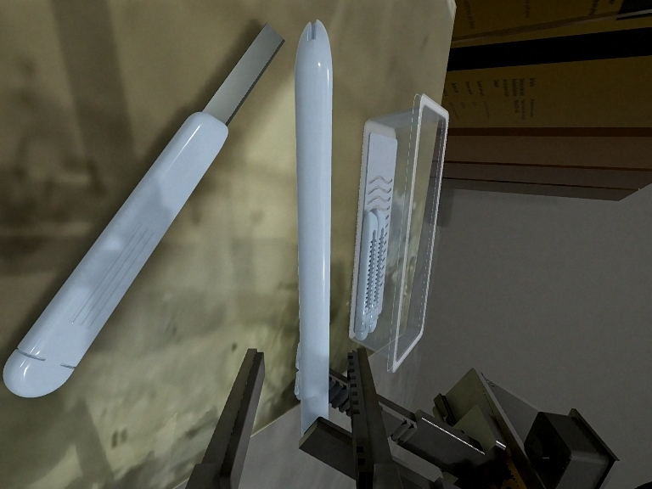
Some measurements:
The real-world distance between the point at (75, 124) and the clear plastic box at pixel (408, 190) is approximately 27 centimeters.
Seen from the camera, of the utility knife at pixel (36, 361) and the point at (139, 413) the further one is the point at (139, 413).
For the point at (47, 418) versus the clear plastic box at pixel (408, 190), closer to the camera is the point at (47, 418).
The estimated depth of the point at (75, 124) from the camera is 15 centimeters.
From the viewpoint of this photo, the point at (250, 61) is 22 centimeters away.
